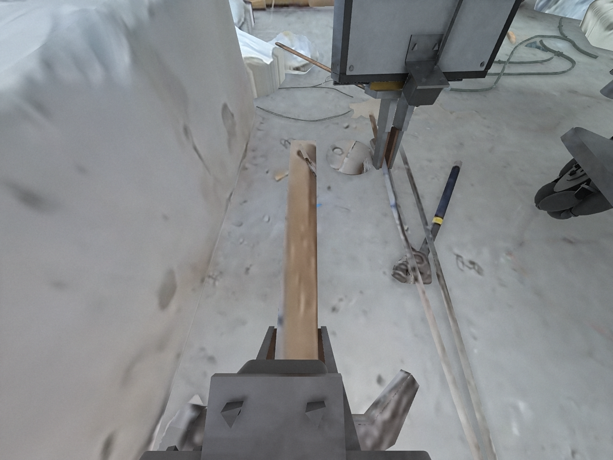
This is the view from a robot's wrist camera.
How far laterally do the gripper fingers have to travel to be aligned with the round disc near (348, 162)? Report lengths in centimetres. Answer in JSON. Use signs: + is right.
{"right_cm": 7.4}

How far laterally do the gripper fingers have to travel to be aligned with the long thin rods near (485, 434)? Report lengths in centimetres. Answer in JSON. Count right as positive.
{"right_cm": 15.7}

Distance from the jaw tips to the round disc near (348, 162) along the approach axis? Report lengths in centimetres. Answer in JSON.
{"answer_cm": 20.1}

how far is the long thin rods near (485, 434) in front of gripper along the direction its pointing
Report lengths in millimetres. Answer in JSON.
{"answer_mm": 18}

